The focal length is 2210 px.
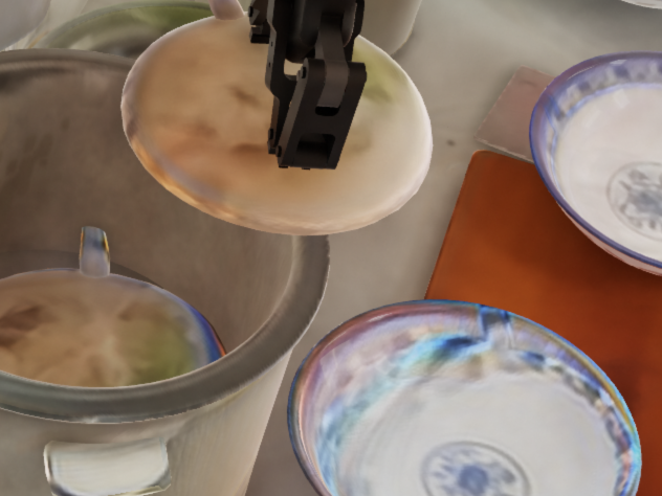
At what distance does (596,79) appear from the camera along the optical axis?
1.313m

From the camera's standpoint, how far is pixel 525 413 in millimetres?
1152

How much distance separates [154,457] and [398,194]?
0.520 ft

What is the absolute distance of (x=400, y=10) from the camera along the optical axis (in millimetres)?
1345

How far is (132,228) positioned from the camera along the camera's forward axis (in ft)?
3.700

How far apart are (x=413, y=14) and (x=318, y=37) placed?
0.463 m

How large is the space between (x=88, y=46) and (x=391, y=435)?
0.320 metres

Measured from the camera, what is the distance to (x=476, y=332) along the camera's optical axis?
1.161 metres

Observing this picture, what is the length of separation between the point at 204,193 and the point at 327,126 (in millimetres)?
67

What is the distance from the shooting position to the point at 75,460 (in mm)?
938

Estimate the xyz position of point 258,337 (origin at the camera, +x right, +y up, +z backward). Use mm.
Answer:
(-32, -39, -968)

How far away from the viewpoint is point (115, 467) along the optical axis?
3.088 feet

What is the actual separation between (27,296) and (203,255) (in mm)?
90

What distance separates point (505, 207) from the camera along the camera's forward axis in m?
1.281

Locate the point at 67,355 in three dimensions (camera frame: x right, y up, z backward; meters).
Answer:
(-0.128, -0.052, -1.067)

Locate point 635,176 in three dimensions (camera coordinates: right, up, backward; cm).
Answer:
(17.8, 4.2, -130.5)

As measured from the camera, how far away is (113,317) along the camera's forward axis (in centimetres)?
108.9

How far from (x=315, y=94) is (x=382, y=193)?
0.276ft
